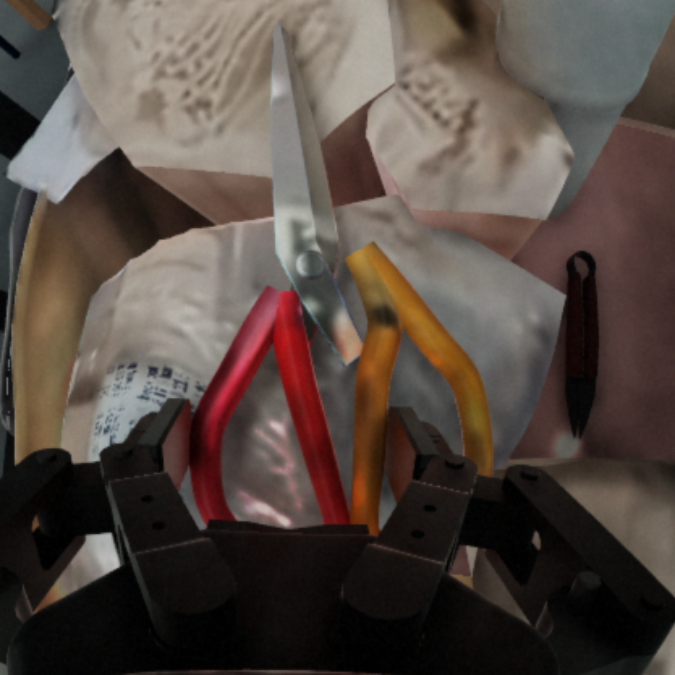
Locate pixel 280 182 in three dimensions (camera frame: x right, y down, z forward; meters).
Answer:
(-0.019, -0.054, 0.162)

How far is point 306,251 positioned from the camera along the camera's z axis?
0.157 metres

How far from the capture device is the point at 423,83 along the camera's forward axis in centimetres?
18.2

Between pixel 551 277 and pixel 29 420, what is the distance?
0.280 metres

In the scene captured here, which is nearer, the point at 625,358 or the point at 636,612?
the point at 636,612

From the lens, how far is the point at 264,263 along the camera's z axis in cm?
19.8

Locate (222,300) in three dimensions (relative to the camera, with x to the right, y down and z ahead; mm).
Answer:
(-46, -15, 190)

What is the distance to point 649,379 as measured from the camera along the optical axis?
0.788 ft

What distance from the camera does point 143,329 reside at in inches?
7.29

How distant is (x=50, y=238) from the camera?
0.656ft

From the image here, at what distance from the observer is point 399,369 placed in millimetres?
192

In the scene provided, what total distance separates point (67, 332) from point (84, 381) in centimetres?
3.5

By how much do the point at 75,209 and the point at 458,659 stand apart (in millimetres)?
248

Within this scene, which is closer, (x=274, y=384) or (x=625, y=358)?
(x=274, y=384)

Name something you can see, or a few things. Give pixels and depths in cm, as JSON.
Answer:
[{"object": "dark red thread snips", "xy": [588, 353], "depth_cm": 24.1}]

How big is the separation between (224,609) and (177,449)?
8.2 cm

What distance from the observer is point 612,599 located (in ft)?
0.217

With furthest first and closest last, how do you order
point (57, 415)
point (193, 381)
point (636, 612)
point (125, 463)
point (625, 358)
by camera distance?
1. point (625, 358)
2. point (57, 415)
3. point (193, 381)
4. point (125, 463)
5. point (636, 612)
